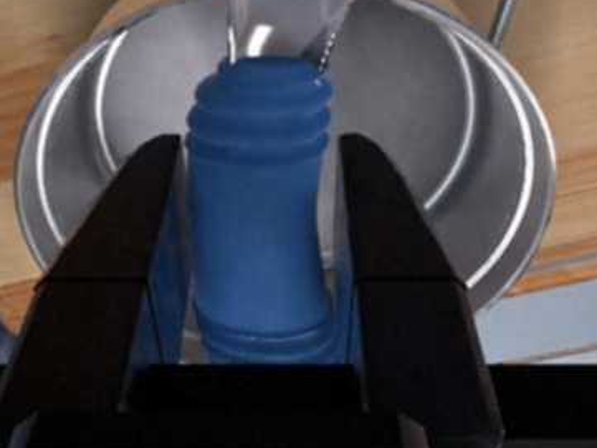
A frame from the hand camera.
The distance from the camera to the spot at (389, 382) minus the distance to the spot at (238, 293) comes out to -36 millimetres.
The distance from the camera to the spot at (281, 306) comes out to 111 millimetres.
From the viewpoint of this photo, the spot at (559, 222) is 175 millimetres away.
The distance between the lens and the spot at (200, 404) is 82 millimetres.
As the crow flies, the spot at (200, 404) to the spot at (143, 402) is 7 millimetres.
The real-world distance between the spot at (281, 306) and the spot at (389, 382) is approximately 39 millimetres.
